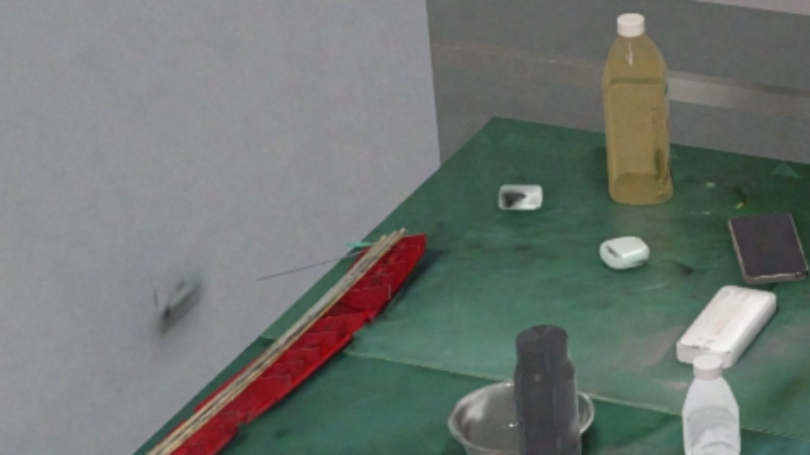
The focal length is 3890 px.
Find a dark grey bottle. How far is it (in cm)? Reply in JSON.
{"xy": [541, 444], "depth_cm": 401.4}
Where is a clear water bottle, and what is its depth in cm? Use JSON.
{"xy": [709, 403], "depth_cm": 395.4}
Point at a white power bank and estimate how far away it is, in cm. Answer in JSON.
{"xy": [741, 317], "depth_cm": 436.3}
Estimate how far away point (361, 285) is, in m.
4.527
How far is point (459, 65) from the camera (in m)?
6.488
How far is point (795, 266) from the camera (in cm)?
448.1
